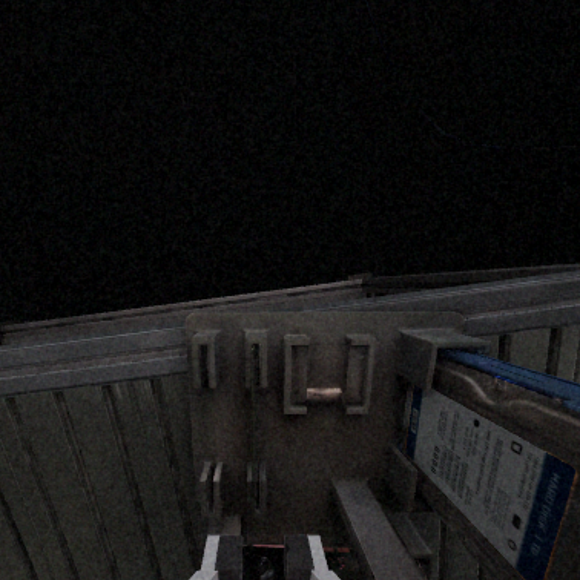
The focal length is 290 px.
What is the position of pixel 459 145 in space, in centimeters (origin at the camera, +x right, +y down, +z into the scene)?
(51.3, -39.9, 114.6)

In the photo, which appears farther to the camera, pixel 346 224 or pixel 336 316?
pixel 346 224

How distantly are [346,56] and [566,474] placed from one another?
121.5cm

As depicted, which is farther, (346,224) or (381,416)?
(346,224)

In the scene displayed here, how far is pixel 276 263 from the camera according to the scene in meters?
1.06

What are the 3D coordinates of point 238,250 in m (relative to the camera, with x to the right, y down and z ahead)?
(-0.190, -0.095, 1.041)

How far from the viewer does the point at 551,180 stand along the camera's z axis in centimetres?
118.8

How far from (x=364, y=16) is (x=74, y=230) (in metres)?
1.08

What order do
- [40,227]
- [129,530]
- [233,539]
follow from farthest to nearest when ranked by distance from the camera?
[40,227]
[129,530]
[233,539]

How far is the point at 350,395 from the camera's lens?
213 millimetres

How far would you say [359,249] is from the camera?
1099 millimetres

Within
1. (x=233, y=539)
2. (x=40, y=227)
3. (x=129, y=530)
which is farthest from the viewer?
(x=40, y=227)

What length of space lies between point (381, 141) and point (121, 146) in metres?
0.81

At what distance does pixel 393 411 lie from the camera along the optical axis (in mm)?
228

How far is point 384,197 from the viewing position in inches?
43.76

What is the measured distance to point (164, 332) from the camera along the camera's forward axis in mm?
211

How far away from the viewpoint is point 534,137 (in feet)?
3.87

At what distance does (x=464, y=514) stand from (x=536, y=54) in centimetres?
141.4

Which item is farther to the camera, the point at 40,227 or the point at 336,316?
the point at 40,227

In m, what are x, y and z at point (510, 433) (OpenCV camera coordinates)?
(0.102, 0.071, 0.135)

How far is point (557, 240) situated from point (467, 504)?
1335mm

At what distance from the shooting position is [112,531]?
0.20 m

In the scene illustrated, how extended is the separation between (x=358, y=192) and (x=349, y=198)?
1.34 inches
